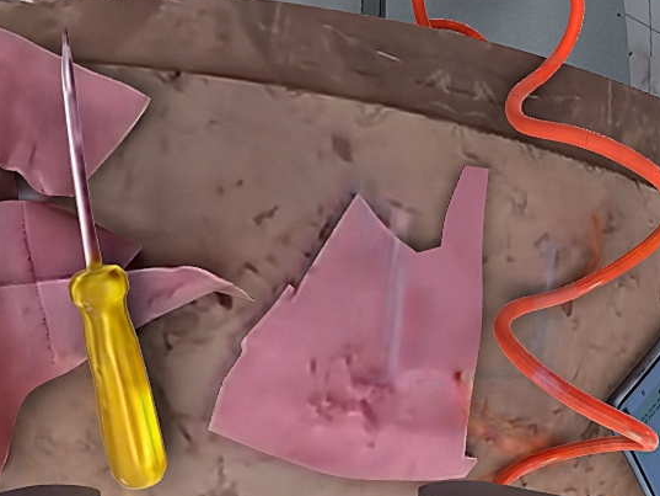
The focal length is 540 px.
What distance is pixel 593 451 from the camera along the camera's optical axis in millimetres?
246

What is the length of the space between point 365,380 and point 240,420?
0.06m

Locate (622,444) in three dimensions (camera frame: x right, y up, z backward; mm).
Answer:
(148, -90, -231)

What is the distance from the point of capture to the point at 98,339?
189 mm

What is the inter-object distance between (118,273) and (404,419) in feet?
0.47

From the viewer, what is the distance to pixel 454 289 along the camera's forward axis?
24.7cm

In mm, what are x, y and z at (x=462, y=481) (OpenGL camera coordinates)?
(42, -69, -151)

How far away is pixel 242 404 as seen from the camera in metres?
0.23

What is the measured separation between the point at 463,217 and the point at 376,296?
5.6cm

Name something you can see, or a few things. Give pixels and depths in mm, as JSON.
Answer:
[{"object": "pink scrap", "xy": [332, 405], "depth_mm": 235}, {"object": "orange coiled air hose", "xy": [616, 150], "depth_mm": 188}, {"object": "yellow handled screwdriver", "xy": [133, 392], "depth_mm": 195}]

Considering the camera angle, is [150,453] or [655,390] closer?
[150,453]

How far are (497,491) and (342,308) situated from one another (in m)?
0.12

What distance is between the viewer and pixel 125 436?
196 millimetres

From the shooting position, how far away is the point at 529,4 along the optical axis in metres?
0.90

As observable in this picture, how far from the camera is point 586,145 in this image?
0.19 metres

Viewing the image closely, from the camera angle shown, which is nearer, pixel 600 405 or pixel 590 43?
pixel 600 405

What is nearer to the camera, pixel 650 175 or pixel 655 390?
pixel 650 175

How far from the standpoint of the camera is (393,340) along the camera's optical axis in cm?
24.0
